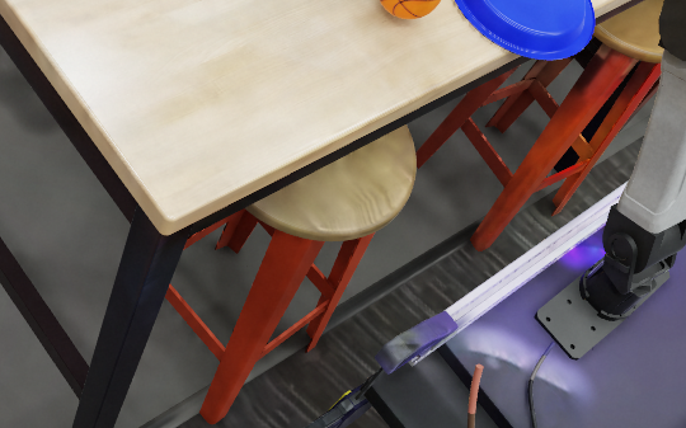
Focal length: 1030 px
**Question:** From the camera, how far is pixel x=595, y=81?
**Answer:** 2.04 meters.

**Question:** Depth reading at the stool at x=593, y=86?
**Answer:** 2.05 meters or so.

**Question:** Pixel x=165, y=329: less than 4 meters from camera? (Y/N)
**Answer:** Y

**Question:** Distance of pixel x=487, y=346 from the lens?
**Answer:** Close to 1.12 meters.

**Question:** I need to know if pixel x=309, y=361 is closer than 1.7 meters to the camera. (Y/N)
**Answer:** N

